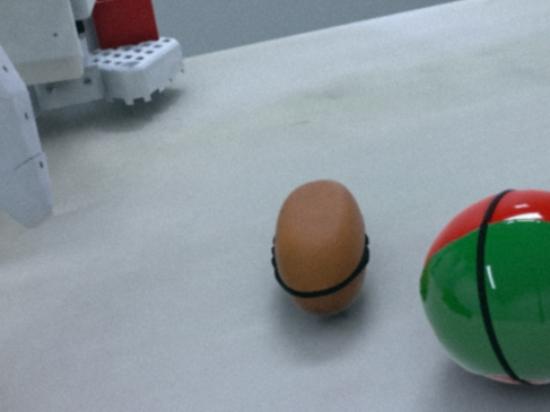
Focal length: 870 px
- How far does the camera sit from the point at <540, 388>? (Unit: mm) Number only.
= 168
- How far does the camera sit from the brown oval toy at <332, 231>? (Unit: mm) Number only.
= 197
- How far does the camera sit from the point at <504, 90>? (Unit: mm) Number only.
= 352
